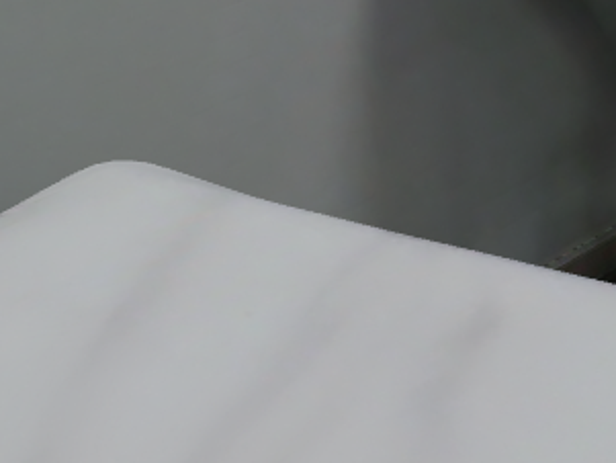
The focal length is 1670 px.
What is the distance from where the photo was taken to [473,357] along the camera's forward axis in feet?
1.774

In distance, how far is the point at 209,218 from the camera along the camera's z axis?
0.679m

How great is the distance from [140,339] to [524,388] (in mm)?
142

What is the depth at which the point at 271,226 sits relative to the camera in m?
0.663

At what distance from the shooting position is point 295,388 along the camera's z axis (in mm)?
536

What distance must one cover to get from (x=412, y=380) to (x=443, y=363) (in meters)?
0.014

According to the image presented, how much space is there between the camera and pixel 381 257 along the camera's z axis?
623 millimetres

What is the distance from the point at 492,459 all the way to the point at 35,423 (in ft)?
0.494

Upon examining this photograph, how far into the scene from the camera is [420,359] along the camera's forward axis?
544 millimetres

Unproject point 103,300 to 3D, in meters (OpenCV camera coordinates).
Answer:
(-0.075, 0.025, 0.617)

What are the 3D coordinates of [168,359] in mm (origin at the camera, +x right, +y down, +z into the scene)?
(-47, 43, 566)

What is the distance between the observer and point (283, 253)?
63.8 centimetres

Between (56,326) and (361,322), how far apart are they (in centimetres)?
11.2

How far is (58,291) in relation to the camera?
0.629 meters

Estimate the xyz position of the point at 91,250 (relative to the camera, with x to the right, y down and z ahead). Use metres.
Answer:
(-0.086, 0.008, 0.662)

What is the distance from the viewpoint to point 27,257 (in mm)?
664
